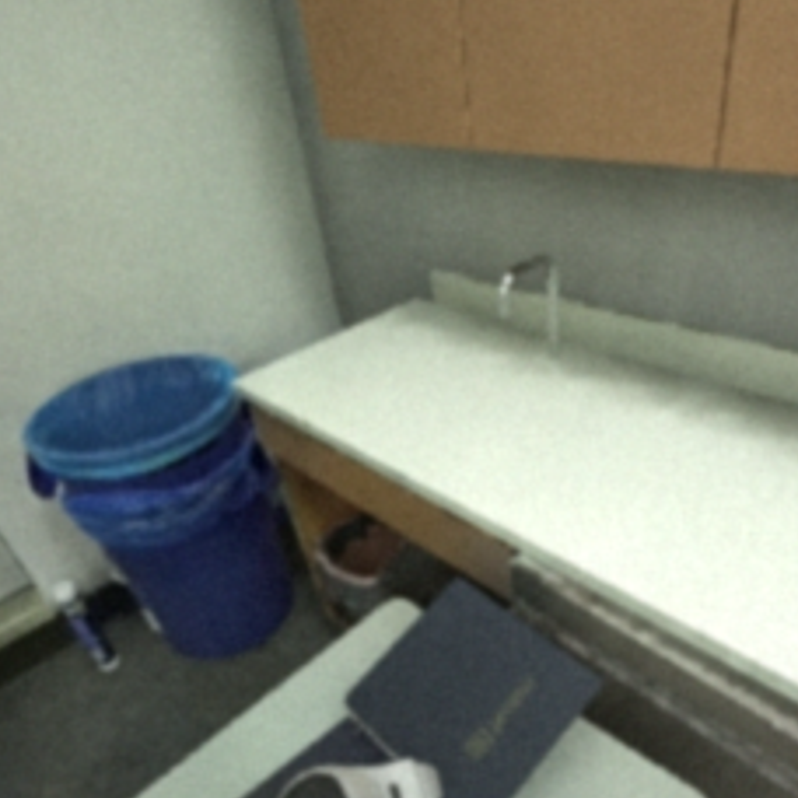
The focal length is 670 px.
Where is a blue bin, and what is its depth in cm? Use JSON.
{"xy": [173, 502], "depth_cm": 169.0}
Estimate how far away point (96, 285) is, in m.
1.87
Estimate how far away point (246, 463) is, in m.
1.83
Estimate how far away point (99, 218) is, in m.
1.81
